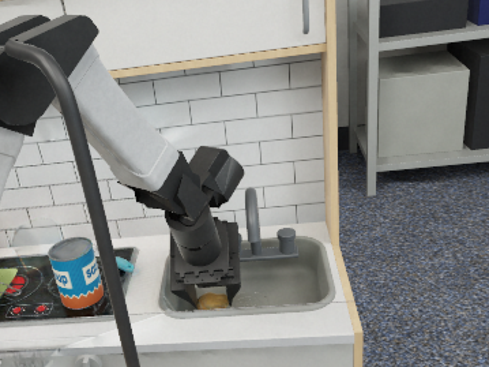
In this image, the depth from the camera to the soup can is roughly 837 millimeters.
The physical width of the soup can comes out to 61 millimeters.
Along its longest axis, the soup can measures 103 millimeters.
